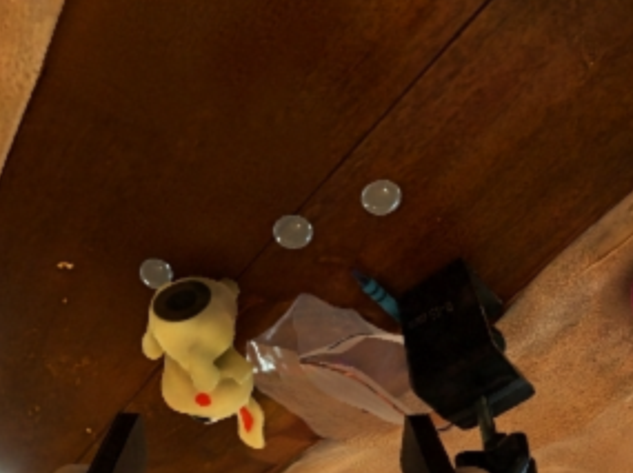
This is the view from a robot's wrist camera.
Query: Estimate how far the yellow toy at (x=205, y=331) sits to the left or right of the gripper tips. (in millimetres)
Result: 35mm to the left
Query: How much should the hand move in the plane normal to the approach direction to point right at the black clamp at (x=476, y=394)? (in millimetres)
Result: 100mm to the right; 29mm down
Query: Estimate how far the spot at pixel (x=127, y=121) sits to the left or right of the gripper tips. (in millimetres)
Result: 71mm to the left
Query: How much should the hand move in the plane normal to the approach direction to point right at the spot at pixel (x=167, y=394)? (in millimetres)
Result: 64mm to the left; 54mm down
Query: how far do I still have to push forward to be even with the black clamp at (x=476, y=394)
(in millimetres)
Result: 58mm
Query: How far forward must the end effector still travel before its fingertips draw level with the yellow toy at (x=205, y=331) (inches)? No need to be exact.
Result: 3in
